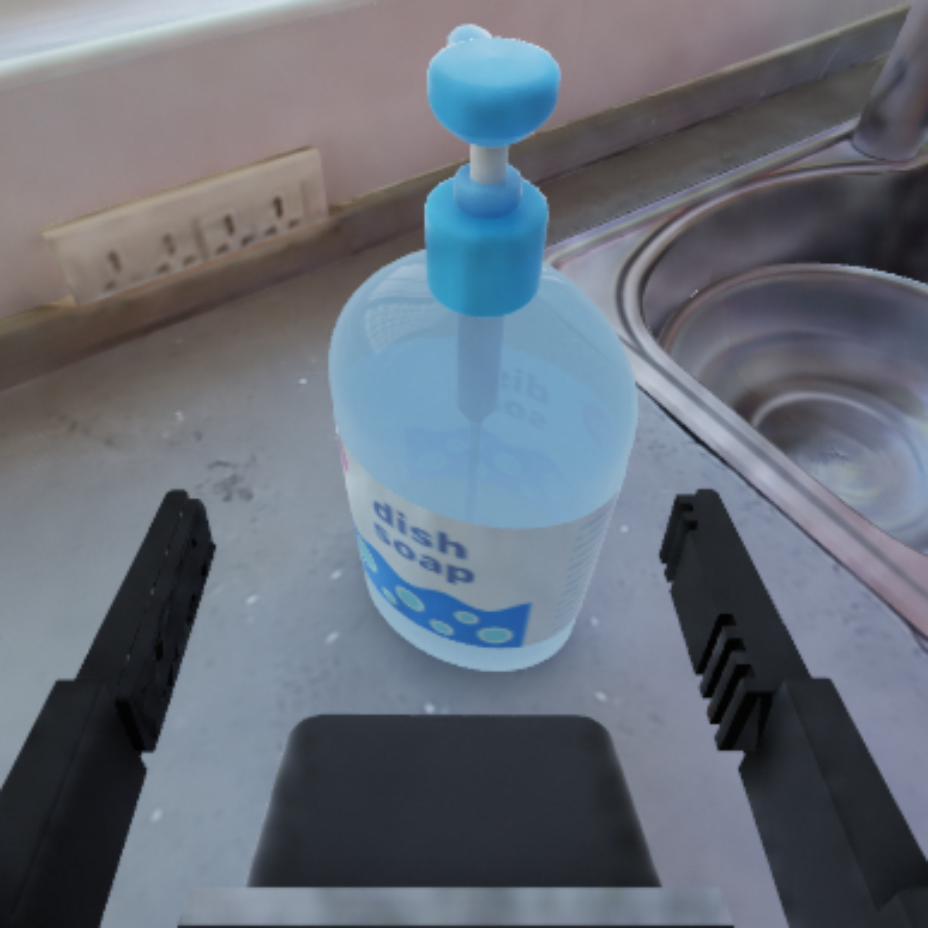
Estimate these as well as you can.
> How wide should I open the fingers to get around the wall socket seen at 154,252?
Around 0.054 meters
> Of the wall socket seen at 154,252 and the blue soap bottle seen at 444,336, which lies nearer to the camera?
The blue soap bottle
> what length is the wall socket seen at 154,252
Around 0.182 meters
